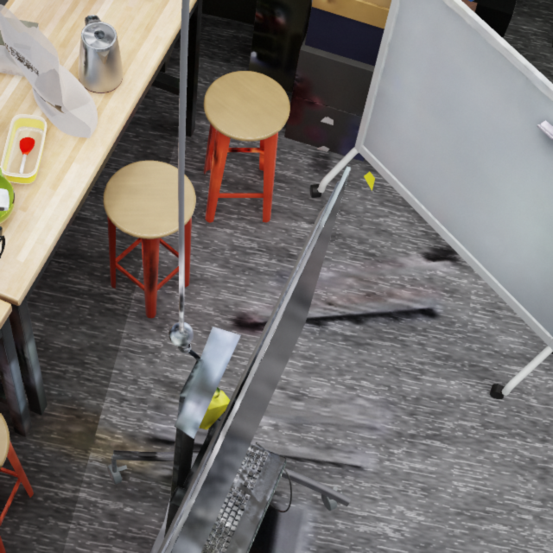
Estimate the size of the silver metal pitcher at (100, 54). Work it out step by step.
Actual size ≈ 25.3 cm
Opposite edges: (100, 20), (100, 93)
Size in pixels = 93 - 20 = 73 px
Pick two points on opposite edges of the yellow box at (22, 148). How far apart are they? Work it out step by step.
Actual size ≈ 12.6 cm
Opposite edges: (5, 144), (42, 153)
Size in pixels = √((42 - 5)² + (153 - 144)²) = 38 px
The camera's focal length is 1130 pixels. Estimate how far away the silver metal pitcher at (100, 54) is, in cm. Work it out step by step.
Depth = focal length × actual size / size in pixels = 1130 × 25.3 / 73 = 391.6 cm
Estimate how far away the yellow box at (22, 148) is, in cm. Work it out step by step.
Depth = focal length × actual size / size in pixels = 1130 × 12.6 / 38 = 374.7 cm
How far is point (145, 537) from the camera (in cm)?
418.1
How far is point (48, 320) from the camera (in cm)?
457.7
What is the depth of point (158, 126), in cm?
510.3
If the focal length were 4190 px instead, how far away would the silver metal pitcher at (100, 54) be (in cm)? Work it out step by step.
Depth = focal length × actual size / size in pixels = 4190 × 25.3 / 73 = 1452.2 cm
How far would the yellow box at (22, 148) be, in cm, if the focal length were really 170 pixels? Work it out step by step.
Depth = focal length × actual size / size in pixels = 170 × 12.6 / 38 = 56.4 cm
